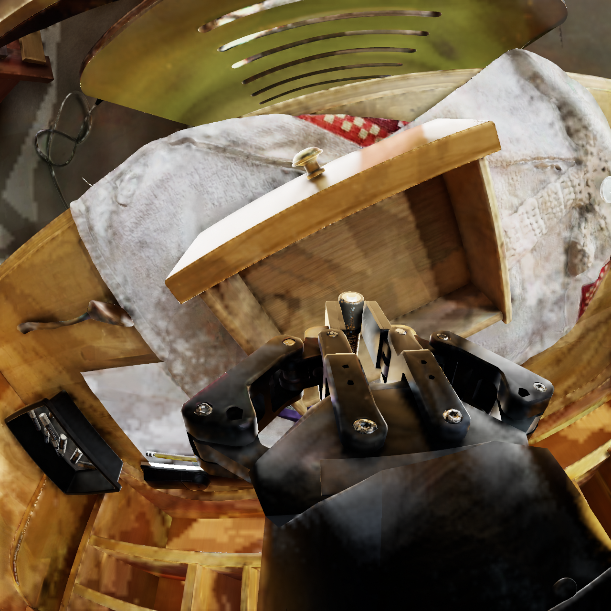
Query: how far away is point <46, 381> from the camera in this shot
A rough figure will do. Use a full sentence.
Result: In this image, the depth of point <46, 381> is roughly 32 cm.
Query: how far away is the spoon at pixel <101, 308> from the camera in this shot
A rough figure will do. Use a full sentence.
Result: In this image, the depth of the spoon at pixel <101, 308> is roughly 26 cm.
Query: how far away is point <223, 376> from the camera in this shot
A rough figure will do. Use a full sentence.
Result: In this image, the depth of point <223, 376> is roughly 10 cm.
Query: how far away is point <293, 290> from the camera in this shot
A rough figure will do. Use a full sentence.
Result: In this image, the depth of point <293, 290> is roughly 25 cm.
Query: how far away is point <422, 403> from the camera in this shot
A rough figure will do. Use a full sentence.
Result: In this image, the depth of point <422, 403> is roughly 8 cm.
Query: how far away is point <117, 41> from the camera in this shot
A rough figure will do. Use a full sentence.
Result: In this image, the depth of point <117, 41> is roughly 13 cm.
